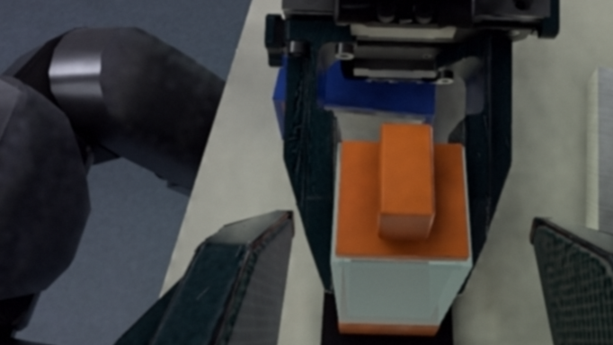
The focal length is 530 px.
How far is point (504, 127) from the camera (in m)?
0.157
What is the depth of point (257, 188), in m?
0.222
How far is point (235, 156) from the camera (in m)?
0.228
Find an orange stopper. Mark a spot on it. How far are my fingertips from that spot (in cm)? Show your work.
Where the fingertips would meet: pixel (413, 224), depth ~ 10.4 cm
Orange stopper: pixel (424, 178), depth ~ 11.6 cm
Forward = object depth - fingertip depth = 11.6 - 10.4 = 1.2 cm
Right of the fingertips ~ 0.3 cm
Down from the fingertips ~ -0.9 cm
Straight-line distance = sqrt(forward**2 + right**2 + down**2) = sqrt(1.2**2 + 0.3**2 + (-0.9)**2) = 1.5 cm
